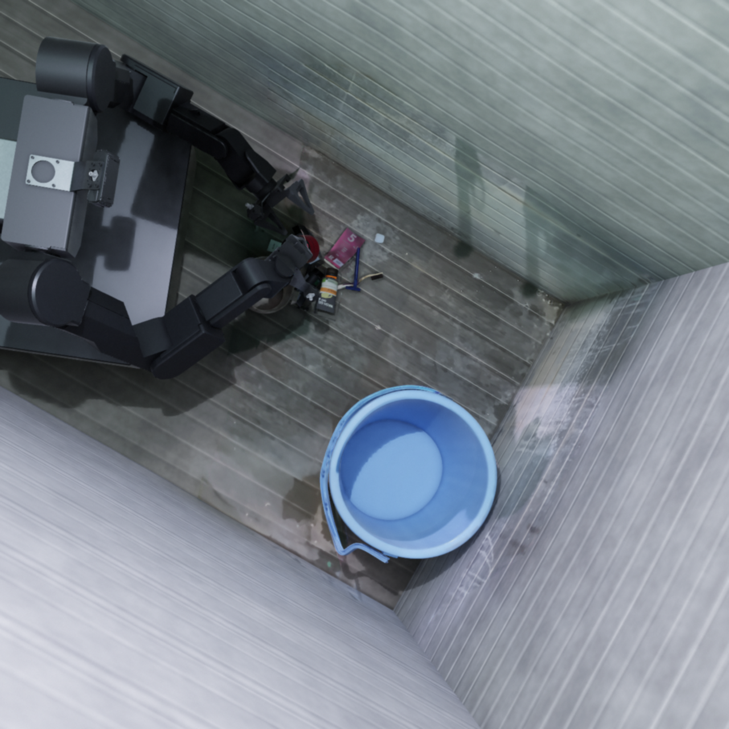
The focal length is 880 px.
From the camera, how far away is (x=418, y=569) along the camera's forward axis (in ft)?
7.588

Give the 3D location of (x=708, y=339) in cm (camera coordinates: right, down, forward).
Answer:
(60.4, -4.5, 154.2)

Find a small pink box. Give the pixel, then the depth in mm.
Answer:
[335,257], 2325 mm

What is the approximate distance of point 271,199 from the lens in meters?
1.942

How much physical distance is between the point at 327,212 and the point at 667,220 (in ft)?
3.240

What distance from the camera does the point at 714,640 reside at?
1084 mm

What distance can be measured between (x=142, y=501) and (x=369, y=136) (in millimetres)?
960

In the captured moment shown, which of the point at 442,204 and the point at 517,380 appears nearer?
the point at 442,204

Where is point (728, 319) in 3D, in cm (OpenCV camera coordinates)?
(62.6, -7.7, 151.2)

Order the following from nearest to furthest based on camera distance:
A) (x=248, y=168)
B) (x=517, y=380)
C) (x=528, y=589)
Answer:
(x=528, y=589)
(x=248, y=168)
(x=517, y=380)

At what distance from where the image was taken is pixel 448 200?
2139mm

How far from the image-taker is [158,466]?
7.385ft

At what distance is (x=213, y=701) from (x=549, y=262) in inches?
60.29

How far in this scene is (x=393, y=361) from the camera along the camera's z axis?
2349mm

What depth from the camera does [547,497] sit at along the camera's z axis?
1.818 m

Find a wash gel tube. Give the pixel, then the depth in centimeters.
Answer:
(327,302), 229.5 centimeters

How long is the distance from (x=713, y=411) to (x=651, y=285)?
60.4 centimetres

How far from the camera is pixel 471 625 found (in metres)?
1.797

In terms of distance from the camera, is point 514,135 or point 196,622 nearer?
point 196,622

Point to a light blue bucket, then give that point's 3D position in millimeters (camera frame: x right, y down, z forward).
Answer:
(406, 495), at (113, 348, 2335)
